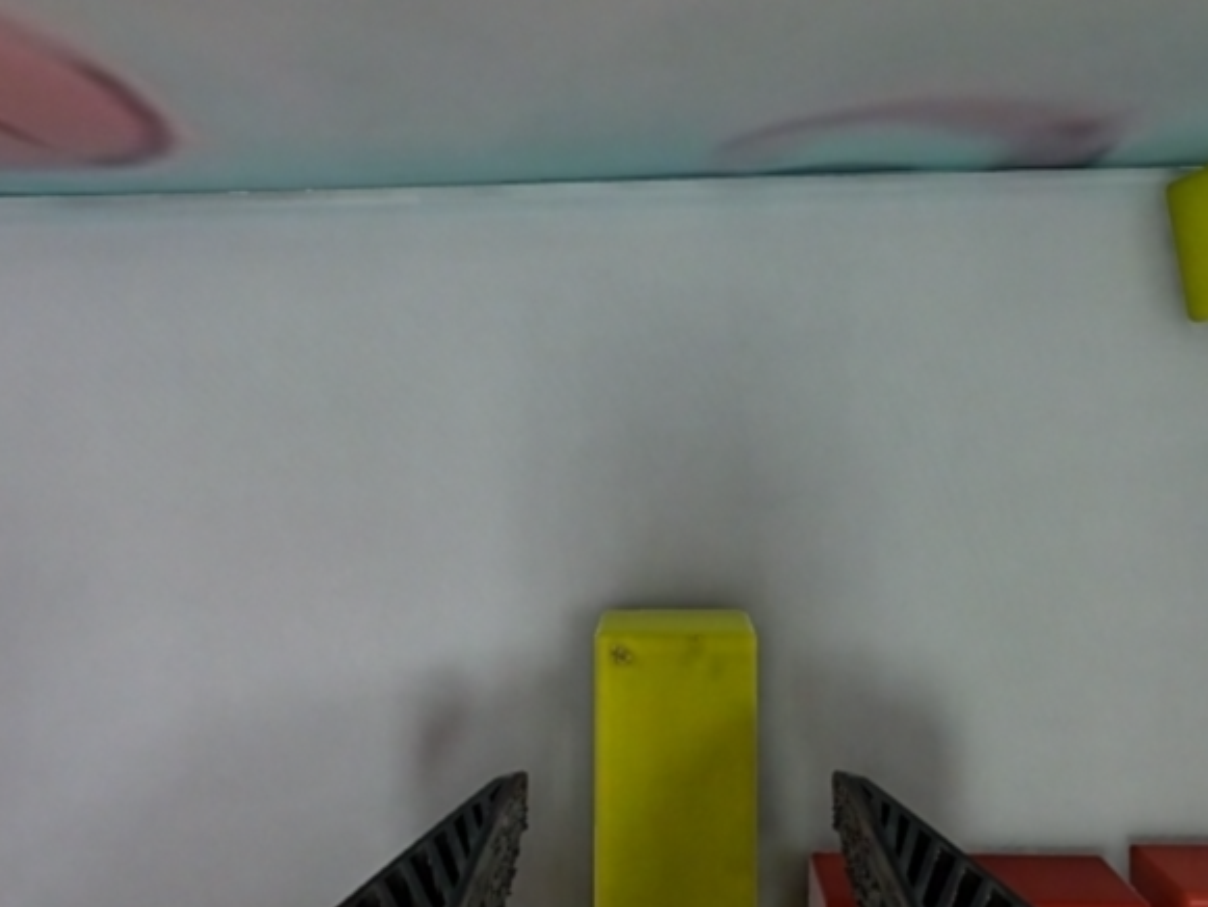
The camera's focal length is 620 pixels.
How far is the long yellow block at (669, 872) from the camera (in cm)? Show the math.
Actual size ≈ 3.0 cm
Opposite edges: (595, 872), (756, 872)
Size in the image = 756 - 595 = 161 px
Depth = focal length * actual size / size in the image = 620 * 3.0 / 161 = 11.6 cm
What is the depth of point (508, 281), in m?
0.132
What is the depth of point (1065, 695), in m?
0.131
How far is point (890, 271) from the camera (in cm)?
13.2
